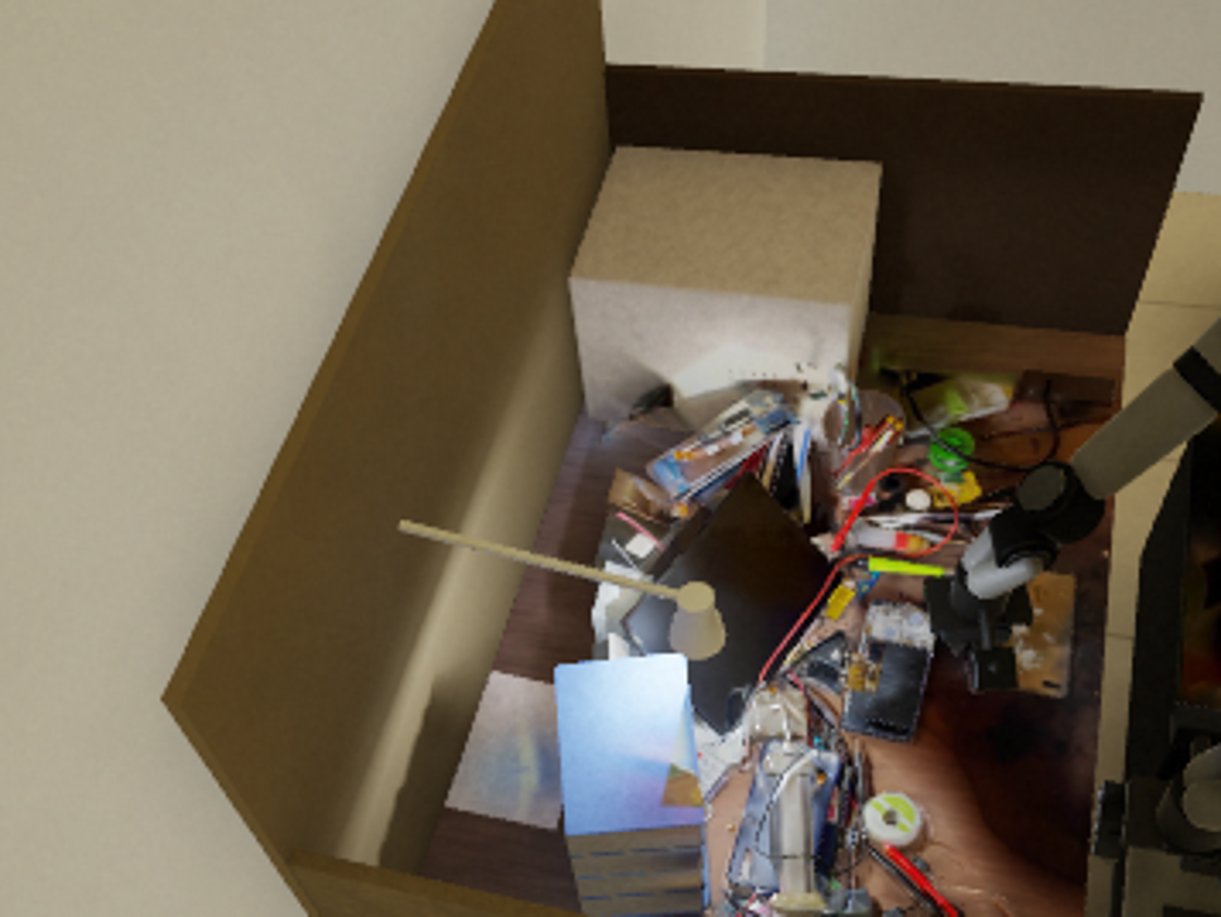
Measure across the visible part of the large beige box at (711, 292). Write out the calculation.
Actual size ≈ 36.4 cm
Edge pixels: (567, 278), (868, 308)
Apparent size = √((868 - 567)² + (308 - 278)²) = 302 px
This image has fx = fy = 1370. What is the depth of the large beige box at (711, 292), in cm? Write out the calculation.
Distance from the camera = focal length × actual size / apparent size = 1370 × 36.4 / 302 = 165.1 cm
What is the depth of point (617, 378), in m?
1.704
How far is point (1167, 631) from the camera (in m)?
2.015
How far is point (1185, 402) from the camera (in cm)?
119.7
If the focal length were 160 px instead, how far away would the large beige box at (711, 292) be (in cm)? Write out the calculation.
Distance from the camera = focal length × actual size / apparent size = 160 × 36.4 / 302 = 19.3 cm
